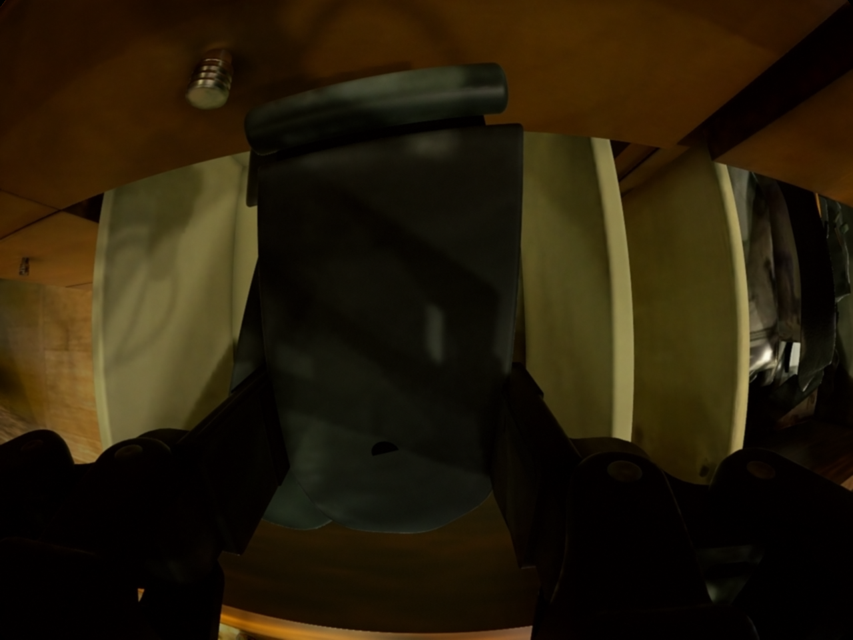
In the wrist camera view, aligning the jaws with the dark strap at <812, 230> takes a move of 26.3 centimetres to the right and 6.5 centimetres up.
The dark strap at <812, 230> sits 13.8 centimetres from the camera.
